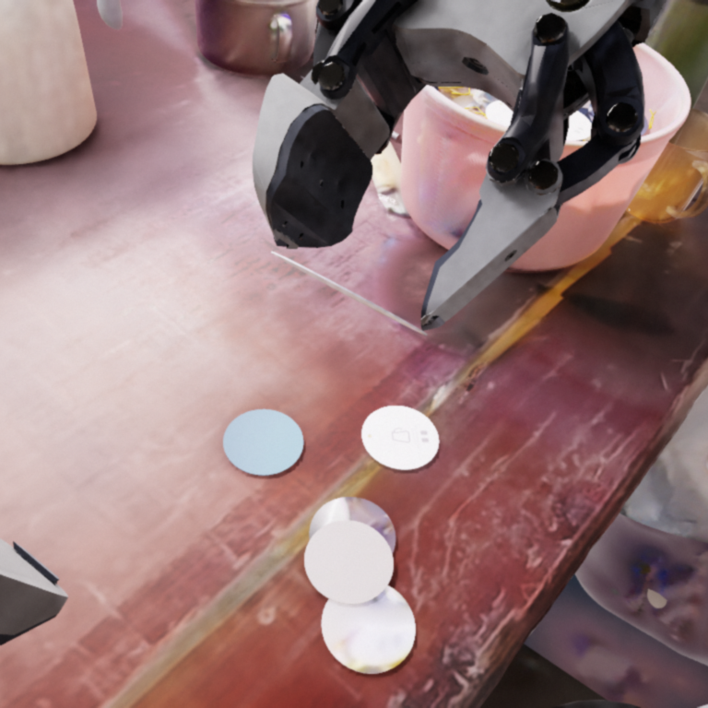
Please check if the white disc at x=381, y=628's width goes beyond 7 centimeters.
Nope.
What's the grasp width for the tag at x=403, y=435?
Around 5.3 centimeters across.
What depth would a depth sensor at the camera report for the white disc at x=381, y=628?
I'd say 41.1 centimeters.
